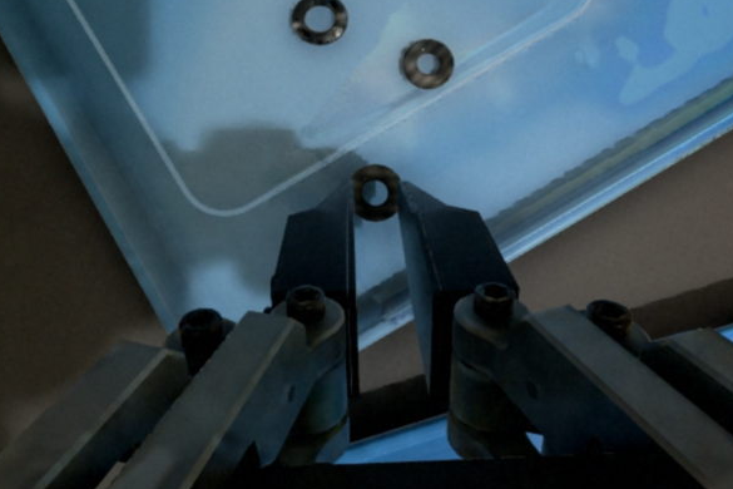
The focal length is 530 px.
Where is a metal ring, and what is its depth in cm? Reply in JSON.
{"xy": [382, 173], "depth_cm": 13.4}
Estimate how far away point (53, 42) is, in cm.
15.6
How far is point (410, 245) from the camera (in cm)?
10.6
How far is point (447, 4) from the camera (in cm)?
15.5
